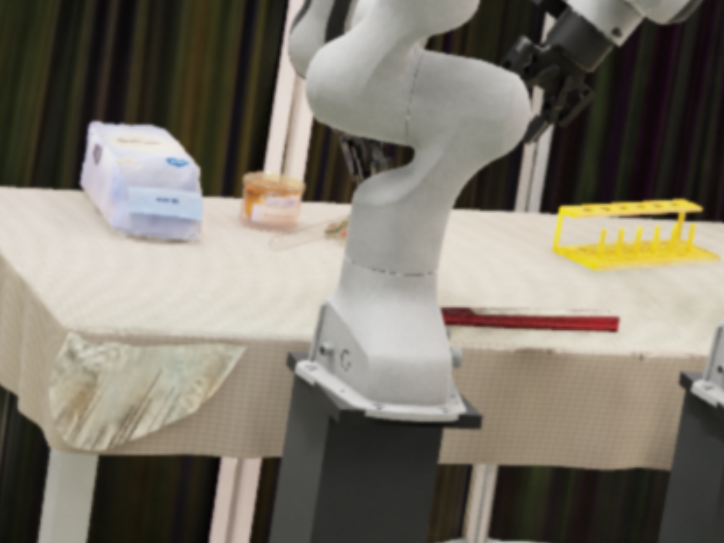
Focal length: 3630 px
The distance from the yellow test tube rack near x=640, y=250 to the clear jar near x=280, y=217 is 0.5 meters.
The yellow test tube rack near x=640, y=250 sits 4.9 meters from the camera.
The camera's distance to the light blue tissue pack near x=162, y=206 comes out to 4.6 meters.
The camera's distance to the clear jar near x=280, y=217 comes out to 4.8 meters.
